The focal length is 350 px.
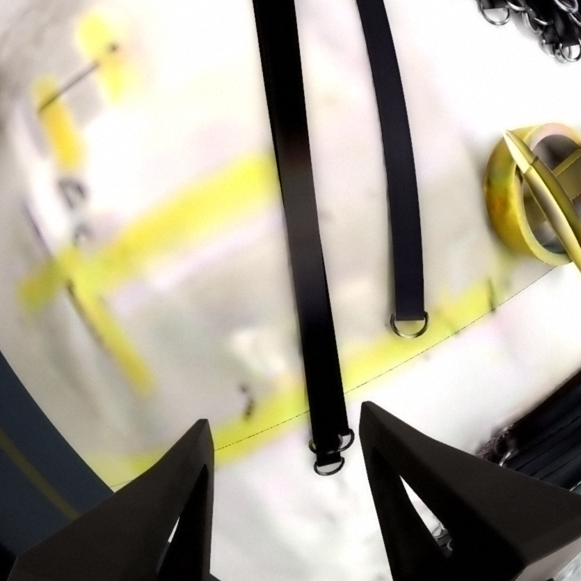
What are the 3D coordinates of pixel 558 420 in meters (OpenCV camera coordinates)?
(0.231, 0.111, 0.228)

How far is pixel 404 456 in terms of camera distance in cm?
7.1

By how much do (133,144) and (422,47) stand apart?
183 mm

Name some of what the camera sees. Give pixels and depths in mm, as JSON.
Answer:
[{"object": "yellow tape roll", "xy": [501, 219], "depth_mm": 189}, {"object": "black ringed strap", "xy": [410, 246], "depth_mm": 194}, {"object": "olive-yellow rectangular block", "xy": [573, 176], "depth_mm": 167}]

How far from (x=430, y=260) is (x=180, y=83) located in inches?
7.14

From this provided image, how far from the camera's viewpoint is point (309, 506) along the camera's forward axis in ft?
0.84

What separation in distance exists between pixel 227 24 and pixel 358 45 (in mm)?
77

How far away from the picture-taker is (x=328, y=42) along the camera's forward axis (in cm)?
16.7

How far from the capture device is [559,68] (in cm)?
17.6

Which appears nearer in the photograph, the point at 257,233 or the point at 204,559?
the point at 204,559

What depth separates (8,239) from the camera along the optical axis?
17.9 centimetres

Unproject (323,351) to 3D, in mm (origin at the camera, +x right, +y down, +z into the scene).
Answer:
(20, 37, 209)

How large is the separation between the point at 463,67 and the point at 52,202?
271 millimetres

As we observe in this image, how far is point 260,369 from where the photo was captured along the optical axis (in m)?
0.22

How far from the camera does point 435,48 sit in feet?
0.56

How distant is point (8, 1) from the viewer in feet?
0.43

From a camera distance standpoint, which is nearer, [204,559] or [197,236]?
[204,559]

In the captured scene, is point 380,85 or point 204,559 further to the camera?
point 380,85
